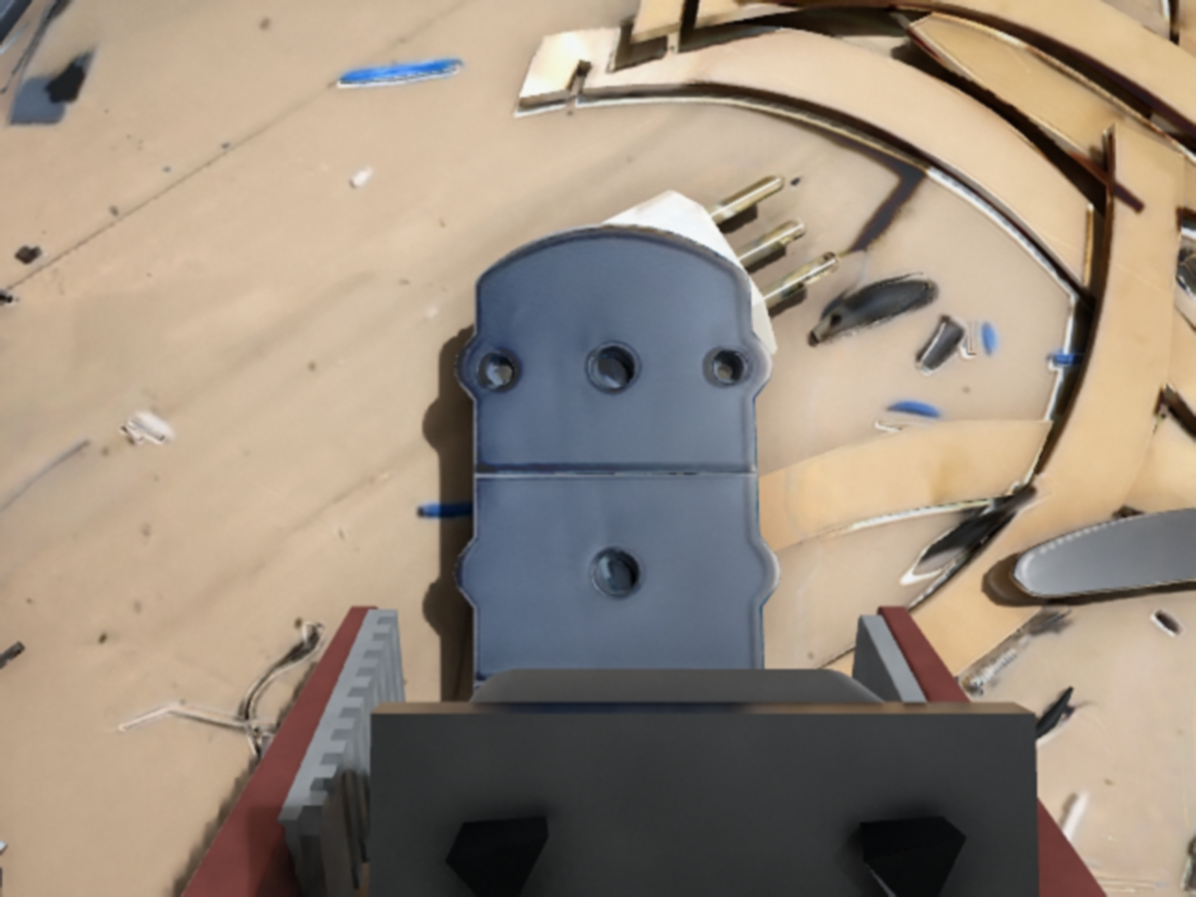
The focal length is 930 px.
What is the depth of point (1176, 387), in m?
0.185
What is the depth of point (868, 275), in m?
0.188
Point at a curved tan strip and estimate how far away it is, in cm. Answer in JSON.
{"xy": [1086, 432], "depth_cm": 17.9}
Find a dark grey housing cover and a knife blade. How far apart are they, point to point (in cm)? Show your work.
Dark grey housing cover: at (561, 576), depth ≈ 15.0 cm
Knife blade: at (1047, 570), depth ≈ 16.7 cm
Offset across the image ≈ 8.7 cm
Depth offset = 16.7 - 15.0 = 1.7 cm
Distance = √(offset across the image² + depth offset²) = √(8.7² + 1.7²) = 8.9 cm
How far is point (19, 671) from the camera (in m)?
0.165
